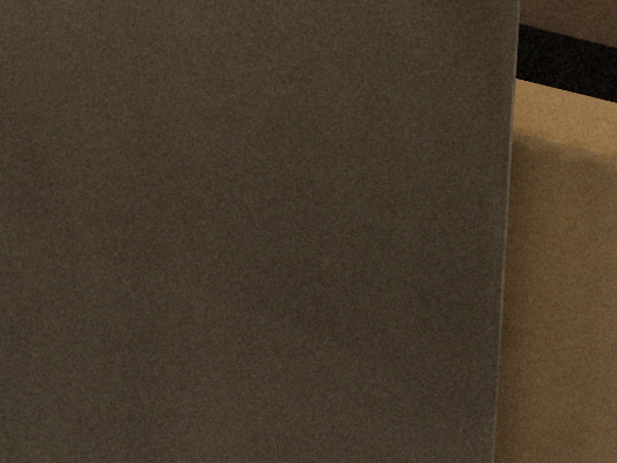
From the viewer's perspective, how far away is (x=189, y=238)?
0.094 meters

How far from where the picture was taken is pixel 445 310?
0.097 metres

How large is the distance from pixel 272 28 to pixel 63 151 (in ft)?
0.058

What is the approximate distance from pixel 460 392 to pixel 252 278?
0.019m

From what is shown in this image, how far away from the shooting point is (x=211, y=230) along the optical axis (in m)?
0.094

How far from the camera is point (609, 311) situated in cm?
12.2

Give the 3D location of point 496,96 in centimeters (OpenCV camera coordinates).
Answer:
(1.4, -1.0, 9.1)

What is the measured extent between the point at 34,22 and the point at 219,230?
20mm

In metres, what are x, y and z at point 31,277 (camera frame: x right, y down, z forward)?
(-0.021, 0.003, 0.094)

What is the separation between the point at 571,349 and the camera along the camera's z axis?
12.3cm

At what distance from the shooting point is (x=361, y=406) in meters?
0.100

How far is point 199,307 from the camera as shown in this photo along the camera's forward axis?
96 mm

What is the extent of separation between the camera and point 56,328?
3.78 inches

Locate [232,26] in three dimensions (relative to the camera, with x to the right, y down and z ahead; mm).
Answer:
(-5, -14, 88)

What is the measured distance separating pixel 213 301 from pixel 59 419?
16 mm

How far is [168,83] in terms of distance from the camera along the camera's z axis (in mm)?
90
